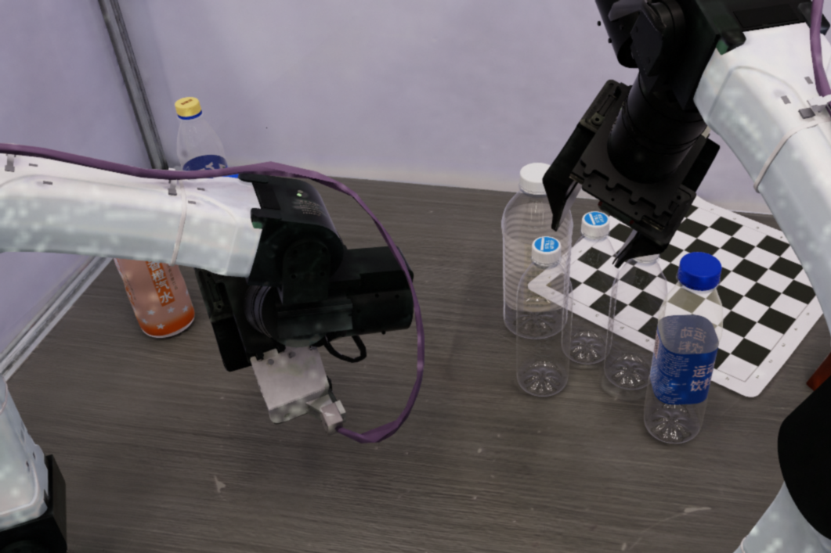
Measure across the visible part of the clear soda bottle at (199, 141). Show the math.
Real span ≈ 5.3 cm
Edge pixels: (177, 146), (219, 138)
Apparent span = √((219 − 177)² + (146 − 138)²) = 43 px
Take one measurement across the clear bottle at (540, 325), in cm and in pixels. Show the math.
Real span ≈ 6.1 cm
Edge pixels: (516, 325), (571, 326)
Apparent span = √((571 − 516)² + (326 − 325)²) = 55 px
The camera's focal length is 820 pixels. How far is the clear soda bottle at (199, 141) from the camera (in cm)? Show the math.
Distance from the camera = focal length × real span ÷ apparent span = 820 × 5.3 ÷ 43 = 101.1 cm
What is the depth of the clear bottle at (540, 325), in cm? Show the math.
Distance from the camera = focal length × real span ÷ apparent span = 820 × 6.1 ÷ 55 = 90.9 cm
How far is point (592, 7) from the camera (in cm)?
112.2
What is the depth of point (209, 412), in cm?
94.5
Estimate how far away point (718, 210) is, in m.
1.242
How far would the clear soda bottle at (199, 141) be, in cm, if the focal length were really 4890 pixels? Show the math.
Distance from the camera = focal length × real span ÷ apparent span = 4890 × 5.3 ÷ 43 = 602.7 cm
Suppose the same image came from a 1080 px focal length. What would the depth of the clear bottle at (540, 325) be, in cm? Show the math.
Distance from the camera = focal length × real span ÷ apparent span = 1080 × 6.1 ÷ 55 = 119.8 cm
